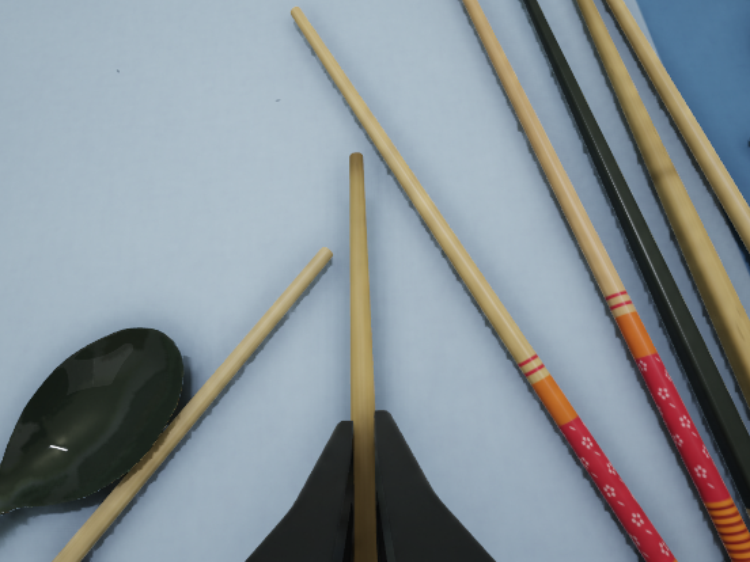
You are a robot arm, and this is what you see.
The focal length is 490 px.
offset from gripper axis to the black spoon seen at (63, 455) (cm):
left by 7.8, down by 1.9
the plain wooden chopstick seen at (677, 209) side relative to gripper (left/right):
right
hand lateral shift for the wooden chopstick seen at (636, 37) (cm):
right by 9.2
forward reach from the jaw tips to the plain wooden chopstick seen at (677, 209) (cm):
5.3
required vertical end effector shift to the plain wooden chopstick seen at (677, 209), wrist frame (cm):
up by 3.6
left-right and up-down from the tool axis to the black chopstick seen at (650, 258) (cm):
right by 8.0, up by 2.5
